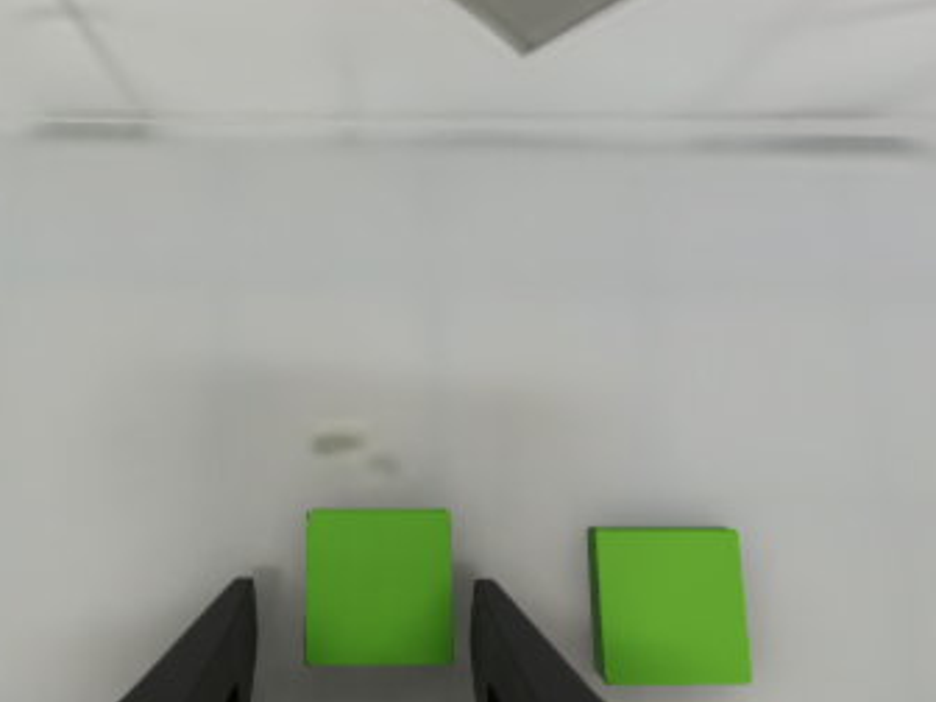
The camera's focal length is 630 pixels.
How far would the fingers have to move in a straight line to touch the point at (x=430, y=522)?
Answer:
18mm
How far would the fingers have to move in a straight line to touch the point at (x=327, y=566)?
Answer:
9mm
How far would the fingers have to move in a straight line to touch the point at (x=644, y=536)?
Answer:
49mm
